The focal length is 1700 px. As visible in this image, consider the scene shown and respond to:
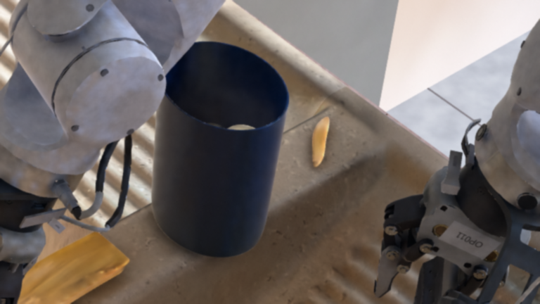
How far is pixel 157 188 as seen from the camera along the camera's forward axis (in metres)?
1.37

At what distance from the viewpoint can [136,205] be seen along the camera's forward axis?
1.54m

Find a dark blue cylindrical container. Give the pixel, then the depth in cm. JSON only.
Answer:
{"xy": [197, 212], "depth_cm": 134.1}

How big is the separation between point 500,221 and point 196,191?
303mm

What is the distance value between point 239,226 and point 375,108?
0.811 ft

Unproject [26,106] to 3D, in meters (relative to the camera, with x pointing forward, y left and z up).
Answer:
(1.175, 0.168, 0.031)

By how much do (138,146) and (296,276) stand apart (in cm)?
21.3

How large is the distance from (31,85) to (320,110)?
0.42 m

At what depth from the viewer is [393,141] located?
151.0 centimetres

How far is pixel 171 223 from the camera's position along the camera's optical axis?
53.81 inches

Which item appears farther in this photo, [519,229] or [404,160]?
[404,160]

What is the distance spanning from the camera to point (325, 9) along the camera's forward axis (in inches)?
102.46

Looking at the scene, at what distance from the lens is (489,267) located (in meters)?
1.15

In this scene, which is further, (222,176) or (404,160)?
(404,160)

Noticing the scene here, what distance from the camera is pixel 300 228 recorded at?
4.788 feet

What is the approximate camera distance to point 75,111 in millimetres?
1098

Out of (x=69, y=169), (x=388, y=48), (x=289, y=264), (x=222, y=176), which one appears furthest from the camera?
(x=388, y=48)

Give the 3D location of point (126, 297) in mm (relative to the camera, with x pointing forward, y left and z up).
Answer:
(1336, 113, -114)
